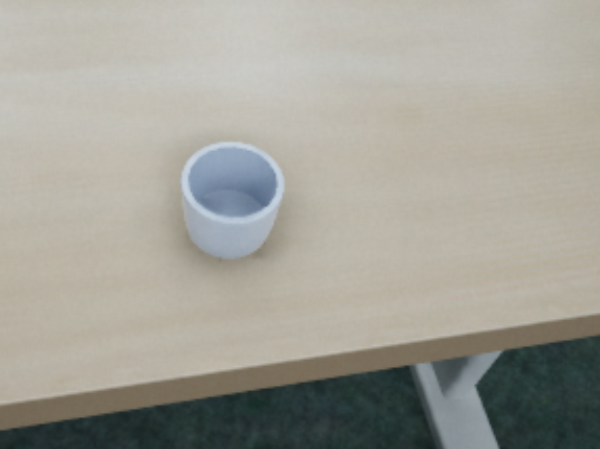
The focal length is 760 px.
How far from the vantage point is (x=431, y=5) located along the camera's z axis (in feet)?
1.017

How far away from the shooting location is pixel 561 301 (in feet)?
0.773

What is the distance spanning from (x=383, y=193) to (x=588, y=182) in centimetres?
7.4

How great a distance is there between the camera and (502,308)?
0.231m

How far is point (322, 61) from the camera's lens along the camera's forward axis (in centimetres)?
28.2

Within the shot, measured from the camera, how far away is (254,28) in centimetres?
28.7

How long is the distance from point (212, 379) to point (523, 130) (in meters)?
0.145

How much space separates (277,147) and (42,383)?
10.6cm

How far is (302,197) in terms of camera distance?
0.802 feet

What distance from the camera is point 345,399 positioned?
2.755 feet

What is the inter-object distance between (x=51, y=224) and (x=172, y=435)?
608 millimetres

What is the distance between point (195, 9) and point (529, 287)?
15.9 centimetres

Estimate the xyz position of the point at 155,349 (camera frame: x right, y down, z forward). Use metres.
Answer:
(-0.039, 0.034, 0.208)

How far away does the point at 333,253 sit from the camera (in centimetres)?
23.4

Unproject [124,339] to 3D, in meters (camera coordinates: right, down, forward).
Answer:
(-0.048, 0.031, 0.208)

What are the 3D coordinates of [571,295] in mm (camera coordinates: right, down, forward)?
(83, 22, 237)

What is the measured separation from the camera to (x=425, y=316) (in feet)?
0.741
